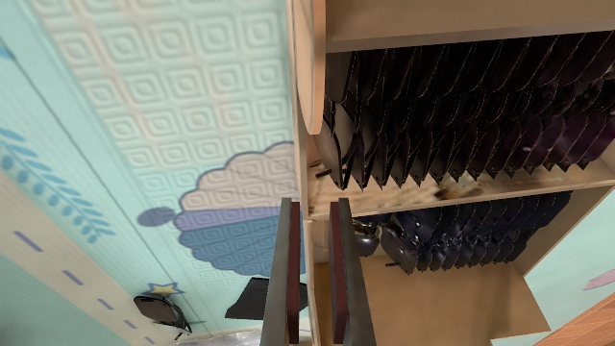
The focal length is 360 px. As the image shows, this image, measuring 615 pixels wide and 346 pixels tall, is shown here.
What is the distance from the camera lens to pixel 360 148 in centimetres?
20.1

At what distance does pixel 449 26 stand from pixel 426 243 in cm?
26.3

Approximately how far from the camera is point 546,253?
0.345m

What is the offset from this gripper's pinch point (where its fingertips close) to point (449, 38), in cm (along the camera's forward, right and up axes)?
(-5.0, 3.2, 5.1)

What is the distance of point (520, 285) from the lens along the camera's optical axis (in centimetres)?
37.9

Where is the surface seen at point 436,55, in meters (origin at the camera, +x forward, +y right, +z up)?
(0.160, 0.057, 0.052)

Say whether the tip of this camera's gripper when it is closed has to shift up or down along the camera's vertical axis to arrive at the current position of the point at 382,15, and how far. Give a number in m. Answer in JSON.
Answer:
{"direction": "up", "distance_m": 0.059}

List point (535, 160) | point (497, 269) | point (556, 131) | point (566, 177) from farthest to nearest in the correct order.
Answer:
point (497, 269) > point (566, 177) > point (535, 160) > point (556, 131)

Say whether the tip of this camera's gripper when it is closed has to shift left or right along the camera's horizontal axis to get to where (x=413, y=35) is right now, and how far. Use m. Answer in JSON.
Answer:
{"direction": "right", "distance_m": 0.022}

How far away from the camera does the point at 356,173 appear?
228 mm

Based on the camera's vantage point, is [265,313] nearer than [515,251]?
Yes

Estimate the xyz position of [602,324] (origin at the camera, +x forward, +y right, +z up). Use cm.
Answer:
(85.3, 69.1, -35.5)

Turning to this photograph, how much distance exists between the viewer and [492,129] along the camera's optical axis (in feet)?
0.678

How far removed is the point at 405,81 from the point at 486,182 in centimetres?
12.1

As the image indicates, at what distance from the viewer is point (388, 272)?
38.8 cm

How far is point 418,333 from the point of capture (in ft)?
1.149

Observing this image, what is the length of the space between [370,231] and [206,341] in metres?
0.337

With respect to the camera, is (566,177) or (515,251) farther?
(515,251)

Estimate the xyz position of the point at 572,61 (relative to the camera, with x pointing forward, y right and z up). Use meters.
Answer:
(0.180, 0.131, 0.055)

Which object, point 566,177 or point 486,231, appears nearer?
point 566,177

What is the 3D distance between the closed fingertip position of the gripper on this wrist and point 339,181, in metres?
0.085

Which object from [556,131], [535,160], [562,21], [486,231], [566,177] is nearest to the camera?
[562,21]

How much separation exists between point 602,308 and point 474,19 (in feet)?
2.988

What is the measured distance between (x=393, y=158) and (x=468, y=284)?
234 millimetres

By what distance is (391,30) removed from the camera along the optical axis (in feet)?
0.288

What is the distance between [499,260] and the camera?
0.361 meters

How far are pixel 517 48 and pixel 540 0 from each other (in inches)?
2.98
